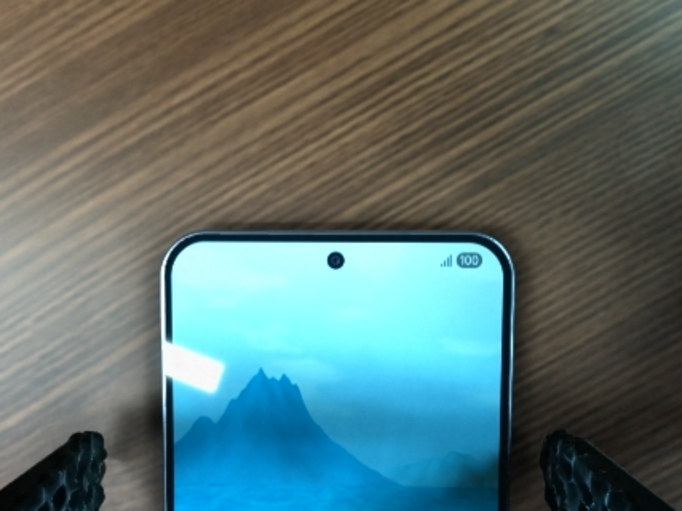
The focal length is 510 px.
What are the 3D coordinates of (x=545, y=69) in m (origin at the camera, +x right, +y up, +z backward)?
(0.043, 0.039, -0.109)

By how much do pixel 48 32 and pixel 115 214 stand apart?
0.041 metres

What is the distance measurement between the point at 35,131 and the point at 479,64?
95 mm

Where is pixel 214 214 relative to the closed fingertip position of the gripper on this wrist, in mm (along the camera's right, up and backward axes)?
(-24, 49, -6)

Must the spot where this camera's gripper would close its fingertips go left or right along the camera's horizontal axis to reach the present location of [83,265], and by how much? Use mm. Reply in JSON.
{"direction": "left", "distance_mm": 52}

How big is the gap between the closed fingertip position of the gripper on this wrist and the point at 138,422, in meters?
0.042

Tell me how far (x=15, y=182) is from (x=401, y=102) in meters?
0.084

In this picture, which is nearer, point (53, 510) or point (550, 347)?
point (53, 510)

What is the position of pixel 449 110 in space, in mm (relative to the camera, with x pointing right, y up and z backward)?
(23, 31, -108)

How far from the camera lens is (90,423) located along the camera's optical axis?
4.31 inches

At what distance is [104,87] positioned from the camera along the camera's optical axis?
106 mm

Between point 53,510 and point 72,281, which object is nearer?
point 53,510

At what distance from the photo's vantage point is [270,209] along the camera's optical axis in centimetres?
10.8

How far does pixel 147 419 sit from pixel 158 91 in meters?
0.071

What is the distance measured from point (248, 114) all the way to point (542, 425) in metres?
0.093

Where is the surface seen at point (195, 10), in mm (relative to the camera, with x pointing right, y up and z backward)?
(-31, 52, -106)

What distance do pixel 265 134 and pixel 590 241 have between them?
73mm

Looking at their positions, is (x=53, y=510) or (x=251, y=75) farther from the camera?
(x=251, y=75)

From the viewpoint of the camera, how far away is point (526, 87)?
0.109 meters

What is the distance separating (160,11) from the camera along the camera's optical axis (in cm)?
10.6

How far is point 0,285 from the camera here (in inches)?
4.23

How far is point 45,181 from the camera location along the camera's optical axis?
10.7 centimetres

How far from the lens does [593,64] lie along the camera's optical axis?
109 mm

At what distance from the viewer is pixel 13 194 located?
106mm
